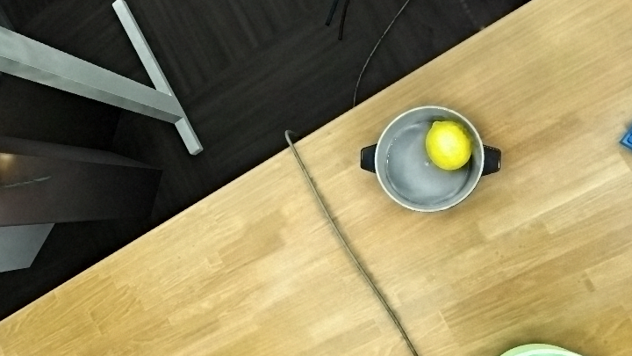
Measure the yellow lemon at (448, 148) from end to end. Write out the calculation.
Physical span ≈ 5.8 cm
Endpoints: (448, 121), (448, 169)
Apparent span = 169 - 121 = 48 px
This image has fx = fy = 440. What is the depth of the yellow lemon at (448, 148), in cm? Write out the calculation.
Depth = focal length * physical span / apparent span = 440 * 5.8 / 48 = 53.2 cm
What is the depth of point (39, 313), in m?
0.761
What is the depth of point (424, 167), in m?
0.573
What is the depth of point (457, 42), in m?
1.267
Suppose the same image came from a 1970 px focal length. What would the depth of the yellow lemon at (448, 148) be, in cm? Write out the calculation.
Depth = focal length * physical span / apparent span = 1970 * 5.8 / 48 = 238.0 cm
